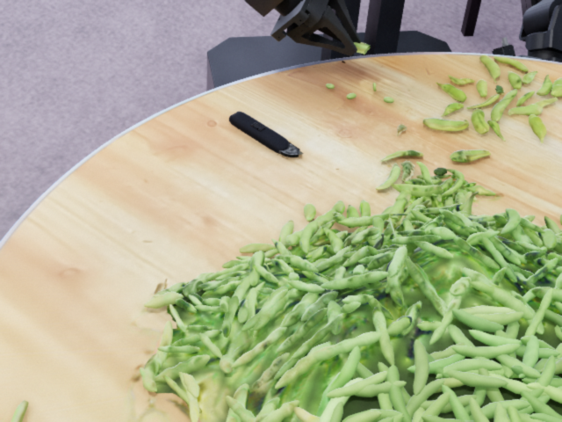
When the green edamame pod seen at x=466, y=156 and pixel x=483, y=237 are compared by distance to the camera, the closer is pixel x=483, y=237.
Measured from the camera, the green bean pod seen at x=536, y=129 is 117.8 centimetres away.
The camera depth at the black utility knife seen at x=286, y=149 is 111.2 centimetres.
The camera depth at pixel x=342, y=17 is 117.7 centimetres.
Pixel x=270, y=272 is at a depth of 94.8 centimetres.
The camera sees pixel x=434, y=374 at a depth of 78.5 centimetres.
In this image, the depth of pixel x=480, y=345 is roughly 80.3 centimetres.
The distance from the camera to pixel x=464, y=284 is 83.3 centimetres.
